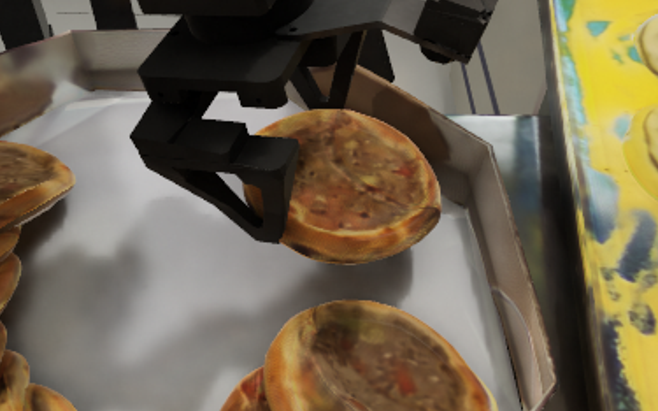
How far back from the lens is pixel (407, 83)?
A. 4.271 metres B. 2.167 metres
B
What distance separates the round meat pastry at (385, 185) from the camera?
A. 0.229 metres B. 0.358 metres C. 0.093 metres D. 0.146 metres
B
Please give distance of pixel (514, 390) from the round meat pastry at (385, 185).
A. 0.083 metres B. 0.123 metres C. 0.056 metres
B
Camera distance of pixel (627, 378)?
A. 0.613 metres B. 0.342 metres C. 1.098 metres D. 1.967 metres
B
Please verify whether the lens is less than 0.8 metres from pixel (141, 352).
A. No B. Yes
B
Guess how far pixel (514, 390) is from the lens.
A. 0.549 metres B. 0.336 metres
B
How far is pixel (627, 378) away from pixel (653, 403)?
0.016 metres
